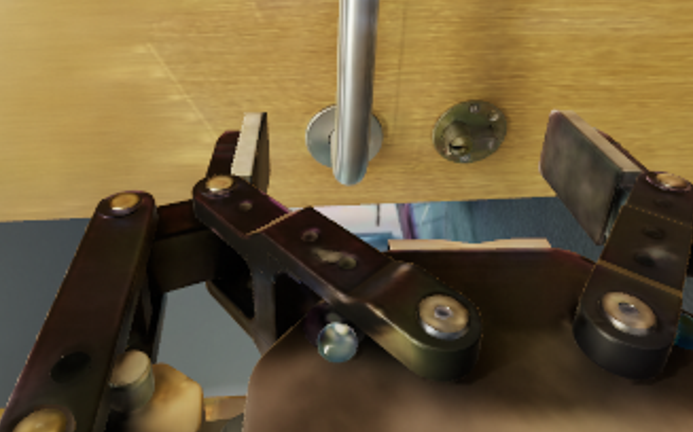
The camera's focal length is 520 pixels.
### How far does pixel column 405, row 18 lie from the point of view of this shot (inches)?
Its depth is about 11in.

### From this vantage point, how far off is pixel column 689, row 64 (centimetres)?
Roughly 31cm.

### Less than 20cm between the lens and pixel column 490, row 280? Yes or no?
Yes.

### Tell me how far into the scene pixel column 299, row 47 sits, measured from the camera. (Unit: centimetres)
It's 29cm away.

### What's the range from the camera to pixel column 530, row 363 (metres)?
Somewhere near 0.08m.

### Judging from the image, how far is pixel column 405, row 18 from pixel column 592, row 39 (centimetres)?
approx 11cm

